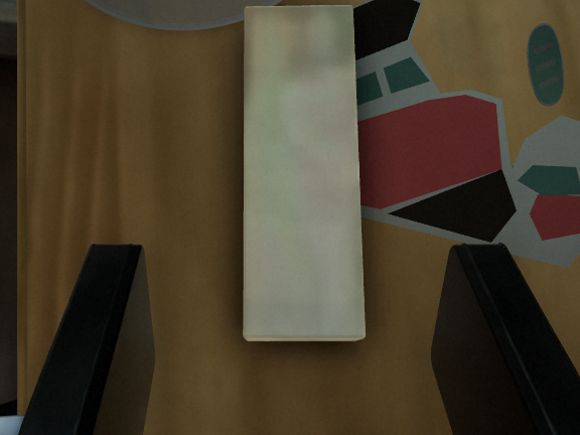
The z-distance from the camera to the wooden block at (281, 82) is 149 mm.
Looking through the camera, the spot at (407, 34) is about 168 mm away.
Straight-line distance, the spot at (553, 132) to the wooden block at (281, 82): 68 mm.
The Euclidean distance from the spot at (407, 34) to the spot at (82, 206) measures 91 mm.
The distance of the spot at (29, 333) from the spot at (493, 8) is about 138 mm.
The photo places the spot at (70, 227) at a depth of 155 mm.
